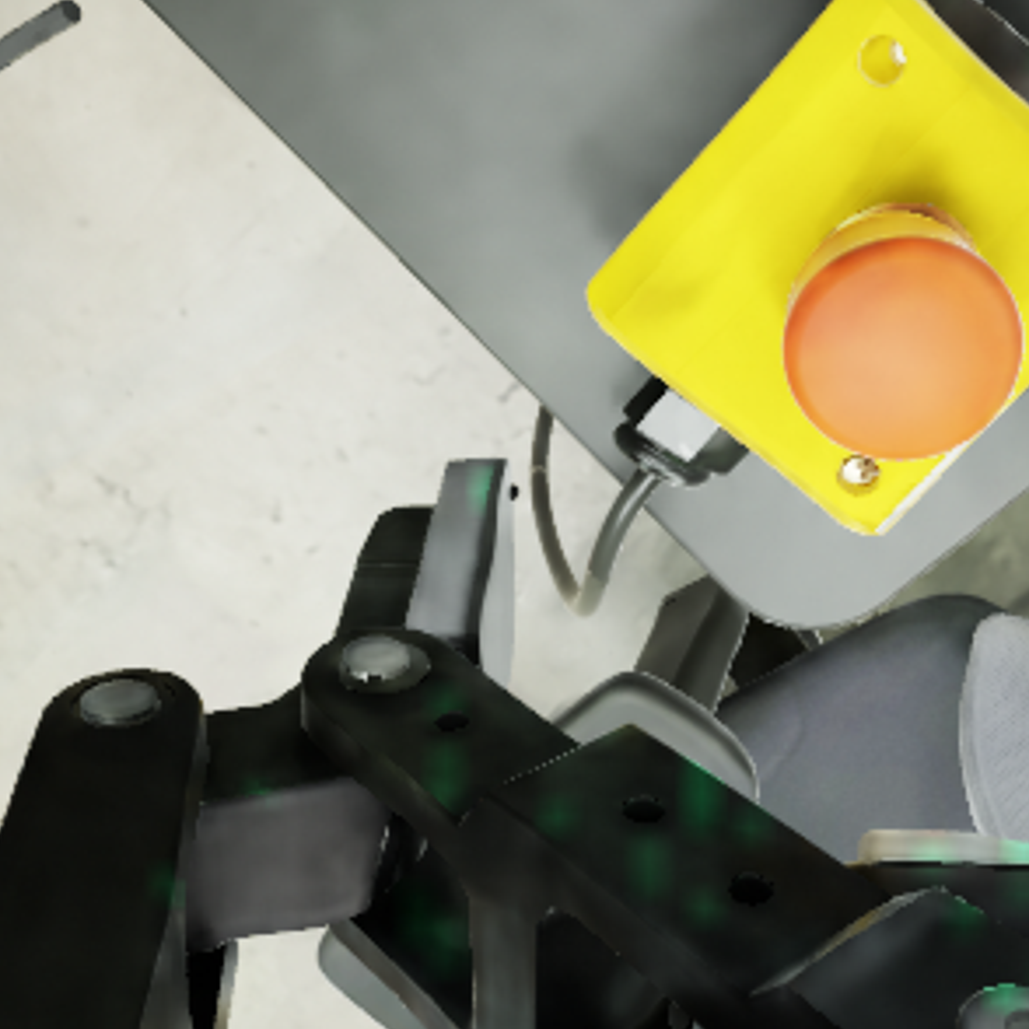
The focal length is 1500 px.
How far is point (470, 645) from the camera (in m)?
0.120
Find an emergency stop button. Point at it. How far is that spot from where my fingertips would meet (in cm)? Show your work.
Where the fingertips would meet: pixel (900, 495), depth ≈ 16.7 cm
Emergency stop button: pixel (908, 348), depth ≈ 23.2 cm
Forward = object depth − fingertip depth = 23.2 − 16.7 = 6.5 cm
Right of the fingertips ≈ 1.6 cm
Down from the fingertips ≈ -2.9 cm
Distance = √(forward² + right² + down²) = √(6.5² + 1.6² + (-2.9)²) = 7.3 cm
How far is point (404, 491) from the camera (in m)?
1.222
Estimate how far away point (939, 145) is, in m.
0.263
